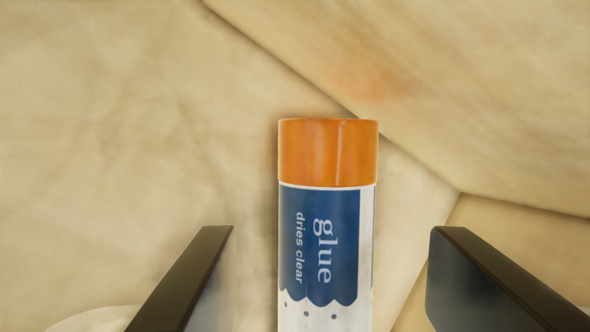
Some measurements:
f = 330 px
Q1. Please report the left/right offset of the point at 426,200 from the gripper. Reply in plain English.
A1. Roughly 4.0 centimeters to the right for the point at 426,200.

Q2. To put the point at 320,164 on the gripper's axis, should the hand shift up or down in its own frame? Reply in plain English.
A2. In the end effector's frame, the vertical direction toward the point at 320,164 is up.

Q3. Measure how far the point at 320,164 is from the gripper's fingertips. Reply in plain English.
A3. approx 2.2 centimeters

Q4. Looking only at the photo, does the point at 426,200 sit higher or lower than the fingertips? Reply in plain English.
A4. In the photo, the point at 426,200 appears higher than the fingertips.

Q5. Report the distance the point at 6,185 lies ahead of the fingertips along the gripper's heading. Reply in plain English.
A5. The point at 6,185: 0.6 centimeters.

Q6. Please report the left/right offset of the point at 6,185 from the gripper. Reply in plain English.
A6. Looks like 7.7 centimeters to the left.

